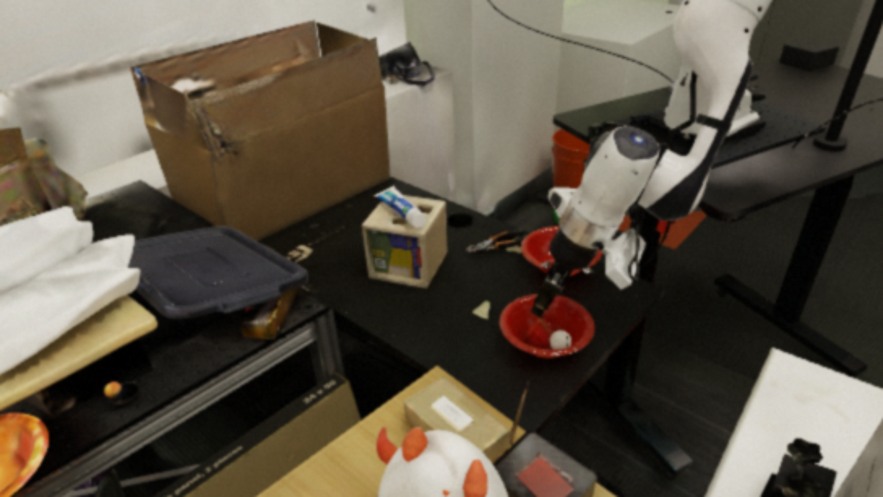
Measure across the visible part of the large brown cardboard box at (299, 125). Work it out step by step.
Physical size ≈ 57.1 cm
Opposite edges: (159, 162), (385, 104)
Size in pixels = √((385 − 159)² + (162 − 104)²) = 233 px
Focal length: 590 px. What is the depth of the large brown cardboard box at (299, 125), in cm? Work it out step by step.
Distance from the camera = focal length × physical size / size in pixels = 590 × 57.1 / 233 = 144.6 cm
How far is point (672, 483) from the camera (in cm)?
170.7
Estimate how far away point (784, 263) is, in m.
2.570
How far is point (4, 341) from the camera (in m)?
0.819
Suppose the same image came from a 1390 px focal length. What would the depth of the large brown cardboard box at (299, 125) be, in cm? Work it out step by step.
Distance from the camera = focal length × physical size / size in pixels = 1390 × 57.1 / 233 = 340.6 cm
